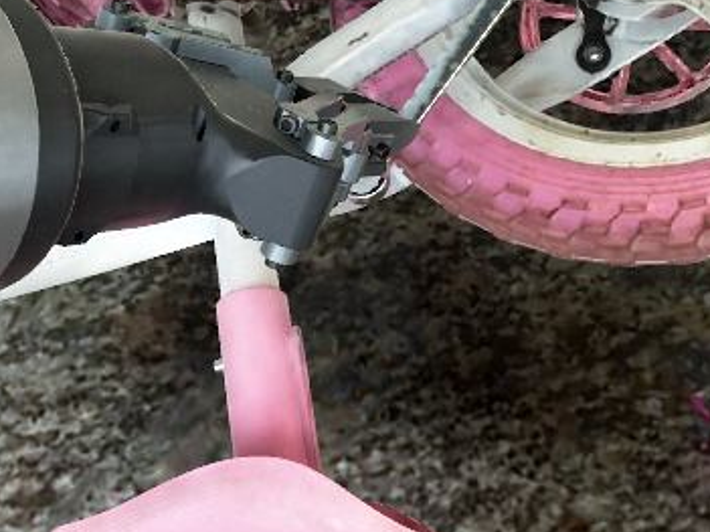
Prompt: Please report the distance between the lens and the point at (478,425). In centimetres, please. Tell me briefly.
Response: The camera is 59.8 cm from the point at (478,425).

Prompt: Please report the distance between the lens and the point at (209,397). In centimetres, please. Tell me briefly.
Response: The camera is 60.6 cm from the point at (209,397).

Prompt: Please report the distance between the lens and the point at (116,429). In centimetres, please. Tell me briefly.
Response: The camera is 60.2 cm from the point at (116,429).

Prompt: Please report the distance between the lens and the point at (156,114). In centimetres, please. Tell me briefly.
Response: The camera is 25.9 cm from the point at (156,114).

